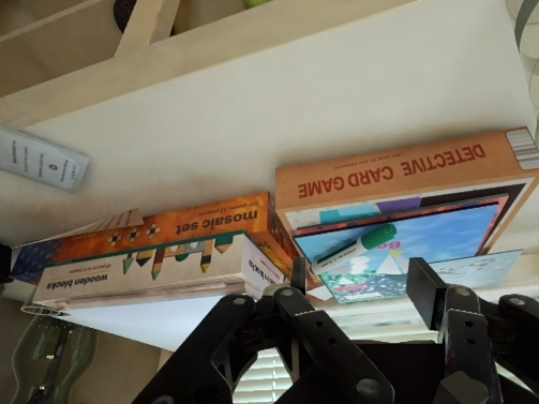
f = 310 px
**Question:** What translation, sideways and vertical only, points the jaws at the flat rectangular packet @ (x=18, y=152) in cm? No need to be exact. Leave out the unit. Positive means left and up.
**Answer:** 29, 6

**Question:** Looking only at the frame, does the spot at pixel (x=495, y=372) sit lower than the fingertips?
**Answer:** yes

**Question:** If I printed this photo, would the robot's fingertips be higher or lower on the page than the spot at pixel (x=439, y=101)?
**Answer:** lower

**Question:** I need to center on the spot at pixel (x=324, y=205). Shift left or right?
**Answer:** left

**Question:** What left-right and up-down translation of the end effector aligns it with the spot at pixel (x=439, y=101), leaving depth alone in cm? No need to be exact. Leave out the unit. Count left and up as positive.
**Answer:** -8, 10

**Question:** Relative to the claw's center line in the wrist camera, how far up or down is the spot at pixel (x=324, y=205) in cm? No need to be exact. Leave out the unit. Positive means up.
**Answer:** 1

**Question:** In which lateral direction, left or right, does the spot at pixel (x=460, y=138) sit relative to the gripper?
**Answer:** right

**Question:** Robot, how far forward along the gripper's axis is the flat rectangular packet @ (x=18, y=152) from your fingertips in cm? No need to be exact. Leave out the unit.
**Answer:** 13

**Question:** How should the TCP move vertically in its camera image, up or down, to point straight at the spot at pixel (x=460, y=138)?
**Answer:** up

